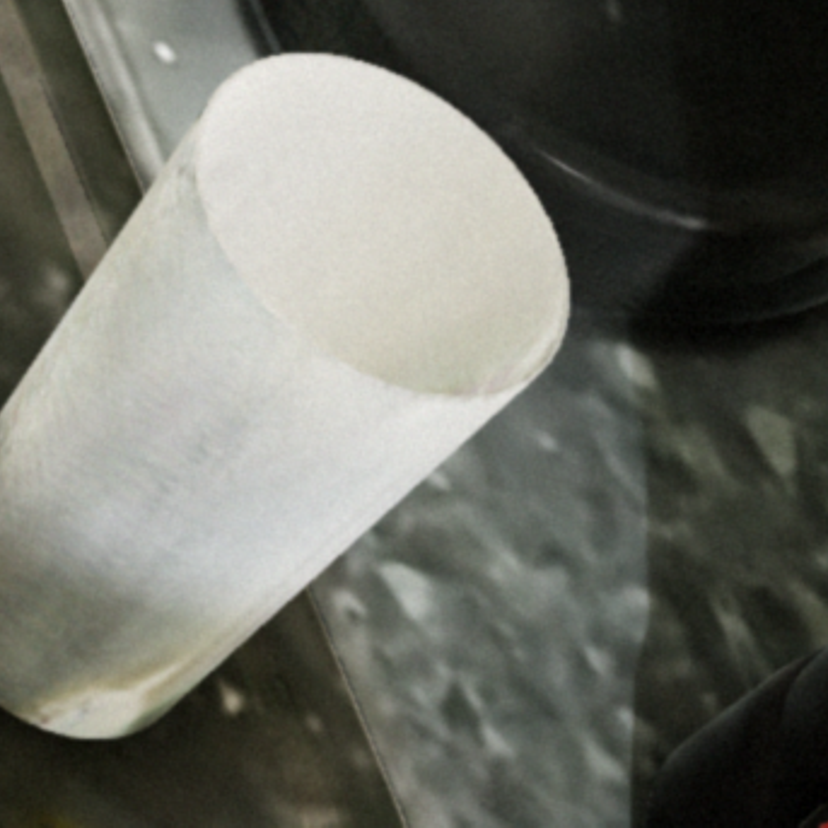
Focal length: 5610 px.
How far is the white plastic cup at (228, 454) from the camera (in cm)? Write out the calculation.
Real span ≈ 16.2 cm
Opposite edges: (45, 728), (458, 113)
Span in the image = sqrt((458 - 45)^2 + (728 - 113)^2) = 741 px
Distance from the camera = focal length * real span / span in the image = 5610 * 16.2 / 741 = 122.6 cm
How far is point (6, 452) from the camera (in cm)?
119.1
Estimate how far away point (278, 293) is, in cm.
121.0
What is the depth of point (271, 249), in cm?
120.3
